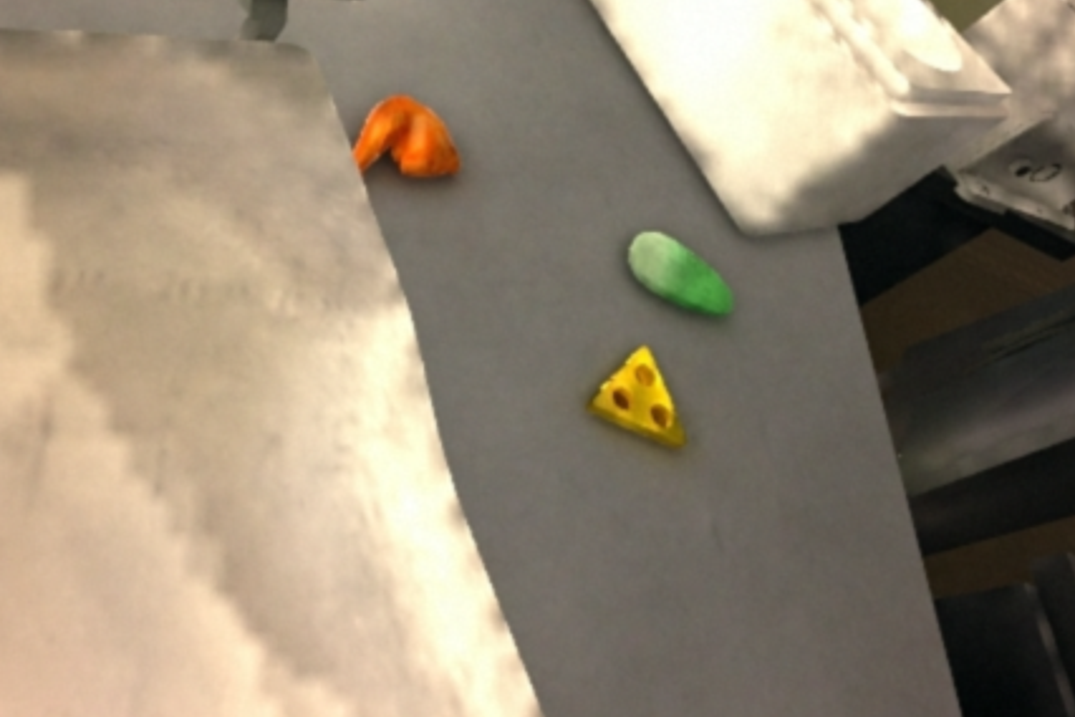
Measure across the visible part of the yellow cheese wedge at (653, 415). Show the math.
Actual size ≈ 4.7 cm
Opposite edges: (613, 375), (683, 445)
Apparent size = √((683 − 613)² + (445 − 375)²) = 99 px
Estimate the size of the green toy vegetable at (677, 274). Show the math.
Actual size ≈ 7.1 cm
Opposite edges: (632, 244), (731, 310)
Apparent size = √((731 − 632)² + (310 − 244)²) = 119 px
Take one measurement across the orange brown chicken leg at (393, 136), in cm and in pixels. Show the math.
Actual size ≈ 4.8 cm
Opposite edges: (360, 138), (449, 134)
Apparent size = √((449 − 360)² + (138 − 134)²) = 89 px
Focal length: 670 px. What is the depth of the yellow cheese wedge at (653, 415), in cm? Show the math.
Depth = focal length × actual size / apparent size = 670 × 4.7 / 99 = 31.8 cm
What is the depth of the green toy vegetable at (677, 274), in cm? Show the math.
Depth = focal length × actual size / apparent size = 670 × 7.1 / 119 = 40.0 cm
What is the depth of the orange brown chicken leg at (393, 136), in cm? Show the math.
Depth = focal length × actual size / apparent size = 670 × 4.8 / 89 = 36.1 cm
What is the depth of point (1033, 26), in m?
0.537
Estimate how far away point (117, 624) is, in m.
0.138
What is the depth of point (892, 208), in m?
0.642
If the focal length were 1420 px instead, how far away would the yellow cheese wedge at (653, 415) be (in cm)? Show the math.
Depth = focal length × actual size / apparent size = 1420 × 4.7 / 99 = 67.4 cm
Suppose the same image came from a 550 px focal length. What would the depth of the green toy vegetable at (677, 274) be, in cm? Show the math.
Depth = focal length × actual size / apparent size = 550 × 7.1 / 119 = 32.8 cm
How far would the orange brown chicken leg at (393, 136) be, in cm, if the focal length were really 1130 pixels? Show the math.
Depth = focal length × actual size / apparent size = 1130 × 4.8 / 89 = 60.9 cm
